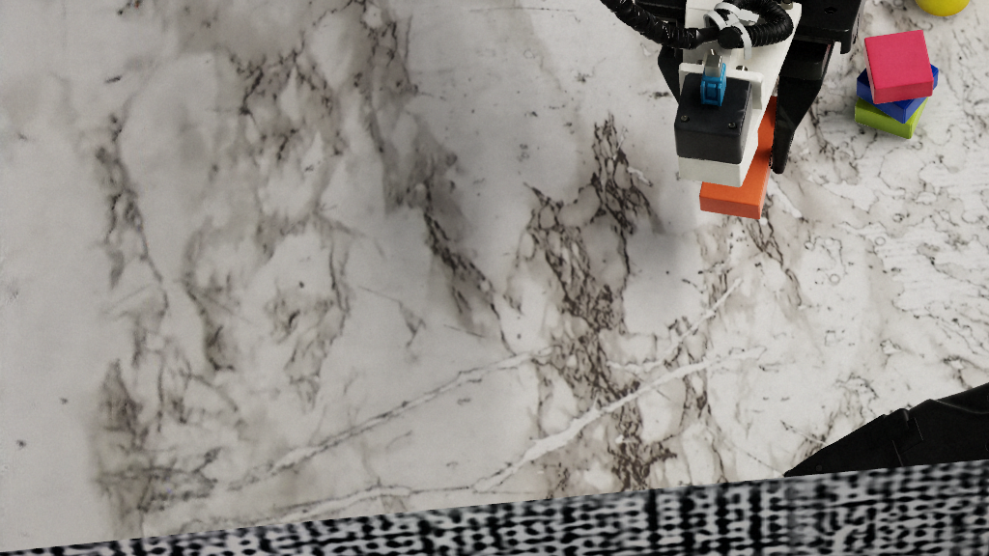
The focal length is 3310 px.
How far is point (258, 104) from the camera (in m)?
1.692
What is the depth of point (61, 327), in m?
1.640
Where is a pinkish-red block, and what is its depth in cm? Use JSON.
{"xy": [888, 70], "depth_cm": 162.1}
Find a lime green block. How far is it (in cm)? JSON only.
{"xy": [865, 109], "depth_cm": 164.8}
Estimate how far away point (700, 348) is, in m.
1.609
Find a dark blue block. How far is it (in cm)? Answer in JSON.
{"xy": [862, 84], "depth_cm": 163.7}
